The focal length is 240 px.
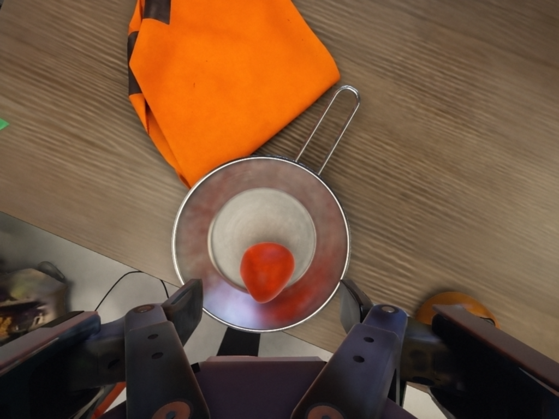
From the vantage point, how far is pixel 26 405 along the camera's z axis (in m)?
0.061

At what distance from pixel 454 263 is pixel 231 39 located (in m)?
0.263

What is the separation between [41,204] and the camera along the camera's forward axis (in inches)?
8.22

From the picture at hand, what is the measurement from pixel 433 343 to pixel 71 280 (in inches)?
46.38

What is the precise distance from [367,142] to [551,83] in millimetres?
162

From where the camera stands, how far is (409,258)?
0.211m

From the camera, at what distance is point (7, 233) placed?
2.926 feet

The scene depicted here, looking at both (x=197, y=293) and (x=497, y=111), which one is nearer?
(x=197, y=293)

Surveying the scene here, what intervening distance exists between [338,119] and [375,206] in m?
0.081

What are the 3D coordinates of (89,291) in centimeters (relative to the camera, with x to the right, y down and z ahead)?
(-70.0, 30.1, 89.9)

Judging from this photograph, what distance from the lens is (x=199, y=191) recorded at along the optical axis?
187 millimetres

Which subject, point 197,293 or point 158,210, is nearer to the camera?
point 197,293

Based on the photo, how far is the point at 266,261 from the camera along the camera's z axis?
0.562ft

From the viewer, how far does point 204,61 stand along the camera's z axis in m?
0.193

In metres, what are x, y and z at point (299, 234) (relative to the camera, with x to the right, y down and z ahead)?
(0.017, 0.021, 0.208)

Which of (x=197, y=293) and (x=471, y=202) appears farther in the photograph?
(x=471, y=202)

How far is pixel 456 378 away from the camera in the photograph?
0.076 metres
